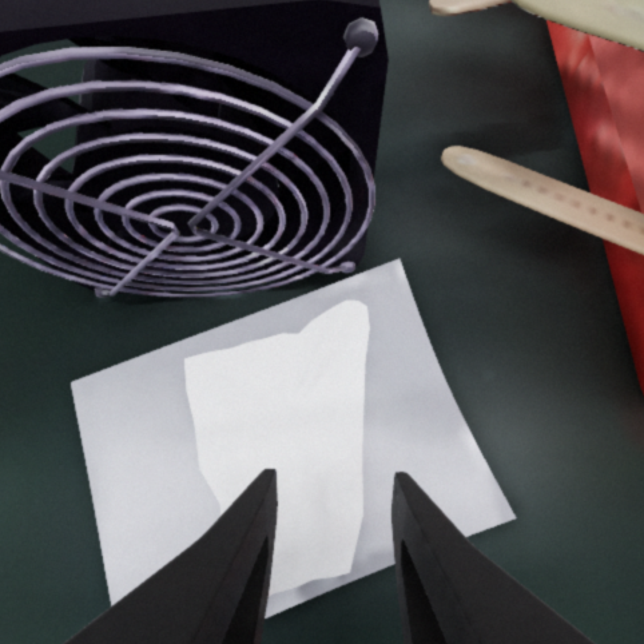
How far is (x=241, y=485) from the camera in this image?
0.536 ft

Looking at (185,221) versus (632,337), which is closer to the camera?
(185,221)

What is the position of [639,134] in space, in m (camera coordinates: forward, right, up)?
(0.161, 0.122, 0.072)

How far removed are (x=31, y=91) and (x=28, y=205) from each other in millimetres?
64

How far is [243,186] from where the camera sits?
0.442 ft

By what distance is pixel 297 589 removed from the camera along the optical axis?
0.15 m

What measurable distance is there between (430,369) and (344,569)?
0.269 ft

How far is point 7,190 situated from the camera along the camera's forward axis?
0.11 metres

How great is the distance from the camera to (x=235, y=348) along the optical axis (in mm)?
181

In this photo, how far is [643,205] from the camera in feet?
0.53

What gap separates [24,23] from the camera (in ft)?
0.26

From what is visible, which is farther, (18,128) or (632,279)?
(632,279)

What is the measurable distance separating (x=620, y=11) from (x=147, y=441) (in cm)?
20.6

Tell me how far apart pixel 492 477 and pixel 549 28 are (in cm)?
23.9

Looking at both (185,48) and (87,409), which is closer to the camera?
(185,48)

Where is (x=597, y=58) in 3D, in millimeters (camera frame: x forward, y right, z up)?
(182, 120, 115)

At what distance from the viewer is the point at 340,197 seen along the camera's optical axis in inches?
6.27

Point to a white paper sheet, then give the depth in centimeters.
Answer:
[150, 444], 17.2 centimeters
